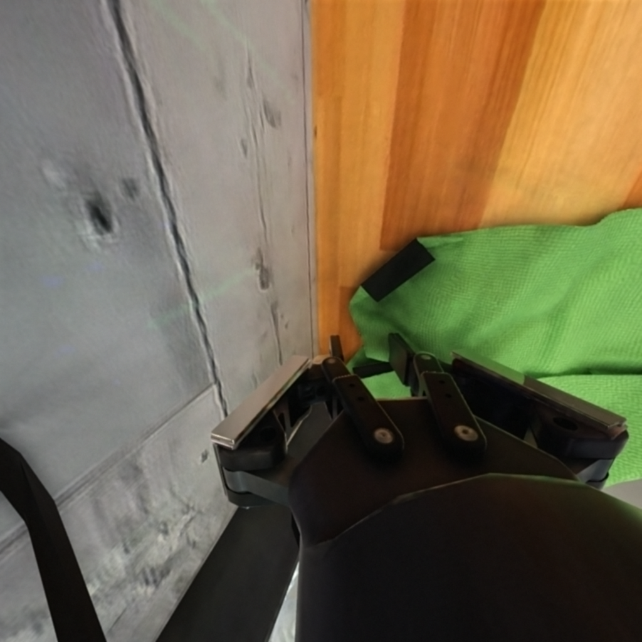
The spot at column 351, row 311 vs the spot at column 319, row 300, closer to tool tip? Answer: spot at column 351, row 311
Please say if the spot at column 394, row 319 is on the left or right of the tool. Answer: right
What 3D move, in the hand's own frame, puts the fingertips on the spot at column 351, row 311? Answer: 0.007 m to the left / 0.019 m up / 0.022 m forward
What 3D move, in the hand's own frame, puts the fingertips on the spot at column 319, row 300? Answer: 0.033 m to the left / 0.023 m up / 0.043 m forward
